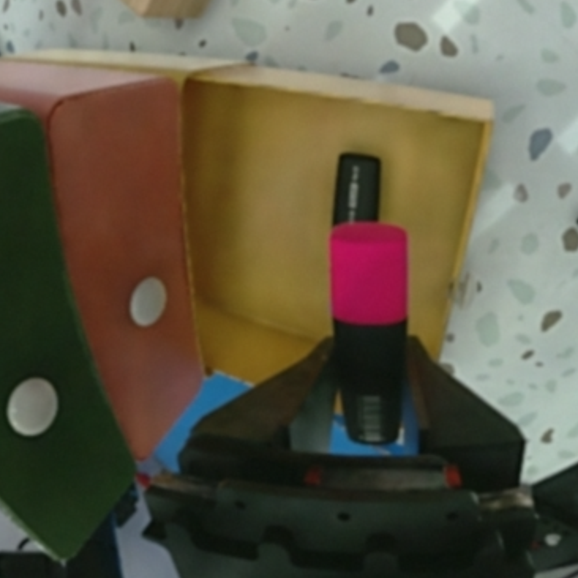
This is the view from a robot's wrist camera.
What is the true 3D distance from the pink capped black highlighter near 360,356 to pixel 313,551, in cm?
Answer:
8.3 cm.
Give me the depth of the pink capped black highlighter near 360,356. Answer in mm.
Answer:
155 mm.
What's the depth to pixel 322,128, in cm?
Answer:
22.9 cm.
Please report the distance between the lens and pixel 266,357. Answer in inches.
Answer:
11.7 in.
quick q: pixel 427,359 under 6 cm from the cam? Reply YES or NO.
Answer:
NO.
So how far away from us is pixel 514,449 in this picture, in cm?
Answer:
8.6 cm.
